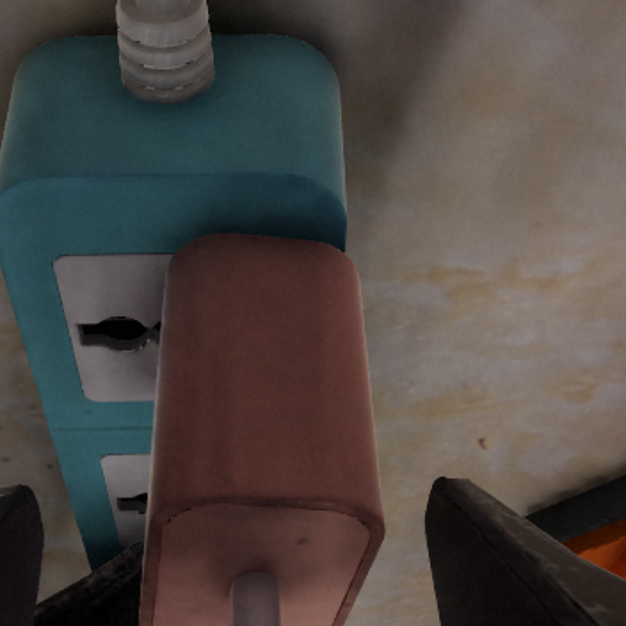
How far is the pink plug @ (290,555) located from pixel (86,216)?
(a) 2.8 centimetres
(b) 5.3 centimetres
b
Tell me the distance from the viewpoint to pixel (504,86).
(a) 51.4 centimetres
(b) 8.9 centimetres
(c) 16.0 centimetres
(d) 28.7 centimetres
c
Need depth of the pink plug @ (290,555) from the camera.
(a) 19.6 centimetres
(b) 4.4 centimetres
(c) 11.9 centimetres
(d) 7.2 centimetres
c
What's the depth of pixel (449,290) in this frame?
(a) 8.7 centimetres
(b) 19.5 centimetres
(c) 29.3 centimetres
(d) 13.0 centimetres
b
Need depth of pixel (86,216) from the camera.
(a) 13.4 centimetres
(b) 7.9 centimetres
a
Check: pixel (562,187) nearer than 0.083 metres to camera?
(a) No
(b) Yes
a
